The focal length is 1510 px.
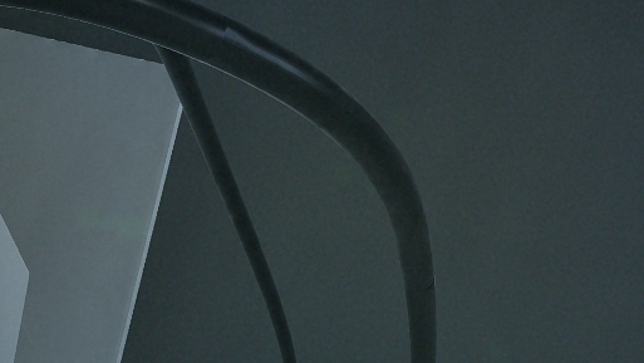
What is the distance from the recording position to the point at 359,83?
99.8 cm

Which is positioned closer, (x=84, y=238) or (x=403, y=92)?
(x=84, y=238)

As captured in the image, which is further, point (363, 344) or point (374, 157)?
point (363, 344)

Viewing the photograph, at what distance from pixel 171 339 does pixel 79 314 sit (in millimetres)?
60

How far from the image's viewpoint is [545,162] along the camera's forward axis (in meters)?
0.99

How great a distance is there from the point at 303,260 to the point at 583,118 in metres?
0.21

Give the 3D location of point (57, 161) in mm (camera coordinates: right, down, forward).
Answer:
(-166, -13, 948)

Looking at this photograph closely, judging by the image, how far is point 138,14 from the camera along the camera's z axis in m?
0.25

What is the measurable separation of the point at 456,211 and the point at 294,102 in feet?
2.31

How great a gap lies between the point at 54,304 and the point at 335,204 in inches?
7.48

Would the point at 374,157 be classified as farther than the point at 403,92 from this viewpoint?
No

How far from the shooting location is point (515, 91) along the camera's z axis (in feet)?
3.30

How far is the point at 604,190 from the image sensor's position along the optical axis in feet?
3.26

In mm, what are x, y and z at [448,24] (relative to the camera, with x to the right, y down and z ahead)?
(85, -106, 1013)

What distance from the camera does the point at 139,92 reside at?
3.161 ft

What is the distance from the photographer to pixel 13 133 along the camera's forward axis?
0.95 meters

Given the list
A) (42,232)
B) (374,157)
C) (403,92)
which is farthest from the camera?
(403,92)

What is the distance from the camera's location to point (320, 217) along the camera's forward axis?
972 millimetres

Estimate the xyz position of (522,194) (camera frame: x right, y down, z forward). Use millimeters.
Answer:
(132, 8, 987)

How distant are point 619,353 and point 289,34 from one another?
300 millimetres

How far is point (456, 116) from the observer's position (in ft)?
3.27

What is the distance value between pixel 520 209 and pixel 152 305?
0.25 metres

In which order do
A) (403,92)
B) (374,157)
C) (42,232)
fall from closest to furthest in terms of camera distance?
(374,157)
(42,232)
(403,92)
